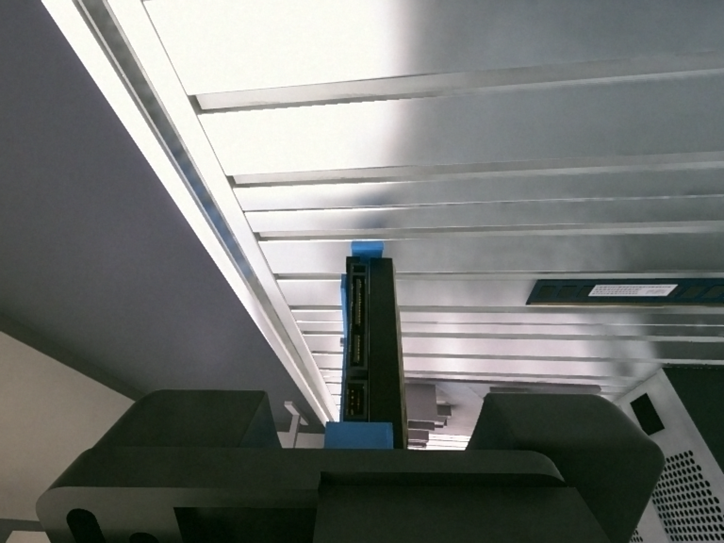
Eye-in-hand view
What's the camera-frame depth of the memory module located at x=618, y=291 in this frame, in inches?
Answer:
It's about 8 in away.
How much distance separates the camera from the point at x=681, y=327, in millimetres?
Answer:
240 mm or so.
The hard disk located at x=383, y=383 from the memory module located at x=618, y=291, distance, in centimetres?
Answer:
Roughly 20 cm in a straight line.
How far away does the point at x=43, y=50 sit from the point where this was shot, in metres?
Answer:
Approximately 0.80 m.
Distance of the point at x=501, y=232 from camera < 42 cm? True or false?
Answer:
True
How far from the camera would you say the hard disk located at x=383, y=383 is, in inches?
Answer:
It's about 4 in away.
